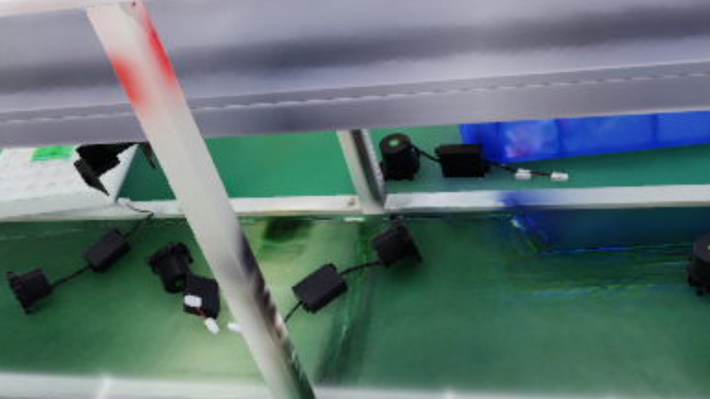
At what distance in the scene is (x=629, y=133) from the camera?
1.669 metres

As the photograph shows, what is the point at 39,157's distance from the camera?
2029 millimetres

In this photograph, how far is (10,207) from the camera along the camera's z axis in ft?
6.436

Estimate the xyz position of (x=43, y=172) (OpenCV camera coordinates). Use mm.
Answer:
(-629, -54, 1993)

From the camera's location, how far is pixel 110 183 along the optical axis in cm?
191.8

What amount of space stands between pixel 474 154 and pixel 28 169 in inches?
36.50

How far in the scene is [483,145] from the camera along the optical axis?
172.6cm

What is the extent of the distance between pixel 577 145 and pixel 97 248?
0.872 meters

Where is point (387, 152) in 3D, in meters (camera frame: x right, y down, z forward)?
(0.056, -0.082, 1.734)

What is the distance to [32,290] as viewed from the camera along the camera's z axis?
1.737 meters

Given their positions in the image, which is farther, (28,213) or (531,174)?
(28,213)

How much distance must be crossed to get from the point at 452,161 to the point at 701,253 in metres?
0.458

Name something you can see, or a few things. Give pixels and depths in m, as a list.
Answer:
- black cylindrical component [385, 246]: 1.589 m

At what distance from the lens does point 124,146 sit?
1781 mm

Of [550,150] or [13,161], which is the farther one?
[13,161]

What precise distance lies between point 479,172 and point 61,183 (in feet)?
2.701

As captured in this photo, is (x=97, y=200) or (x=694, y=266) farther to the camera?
(x=97, y=200)

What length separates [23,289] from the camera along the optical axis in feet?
5.663
